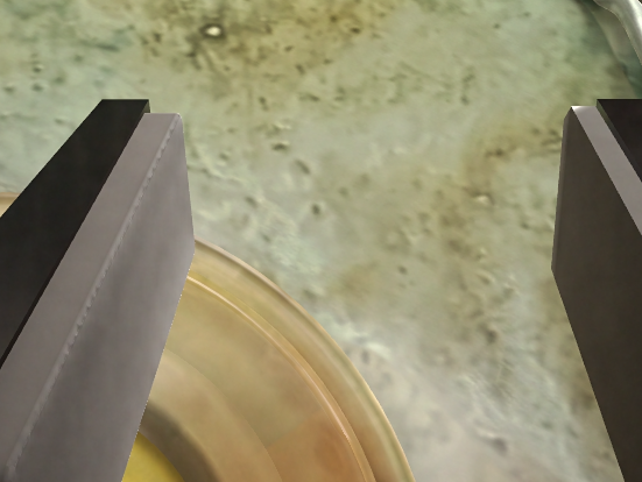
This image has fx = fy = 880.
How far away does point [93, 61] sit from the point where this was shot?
36.4 cm
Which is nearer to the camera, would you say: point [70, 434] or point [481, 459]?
point [70, 434]
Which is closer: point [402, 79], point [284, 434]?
point [284, 434]
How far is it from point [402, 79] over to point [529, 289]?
11.5 cm
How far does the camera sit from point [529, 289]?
35.3 cm
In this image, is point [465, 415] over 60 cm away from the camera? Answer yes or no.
no
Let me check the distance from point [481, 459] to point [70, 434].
27.8 cm
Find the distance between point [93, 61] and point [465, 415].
20.5 cm
